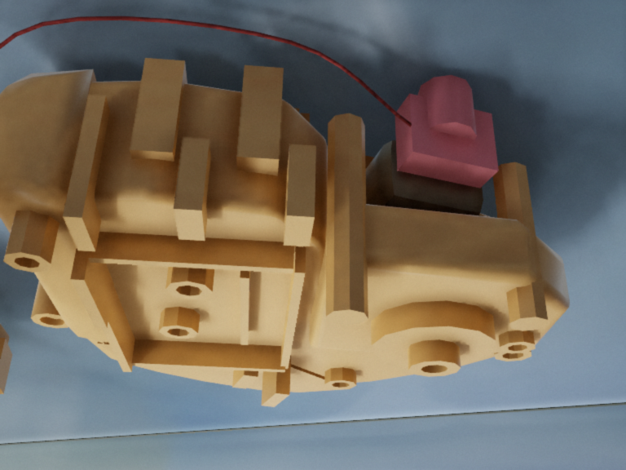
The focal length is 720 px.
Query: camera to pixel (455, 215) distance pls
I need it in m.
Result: 0.088 m
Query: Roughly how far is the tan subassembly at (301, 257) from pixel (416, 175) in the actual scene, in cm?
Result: 1.8 cm
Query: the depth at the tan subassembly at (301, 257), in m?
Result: 0.089 m
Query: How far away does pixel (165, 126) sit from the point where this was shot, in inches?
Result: 3.2 in
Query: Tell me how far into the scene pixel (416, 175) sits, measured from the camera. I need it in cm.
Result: 9.2 cm
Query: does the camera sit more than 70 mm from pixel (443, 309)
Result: Yes
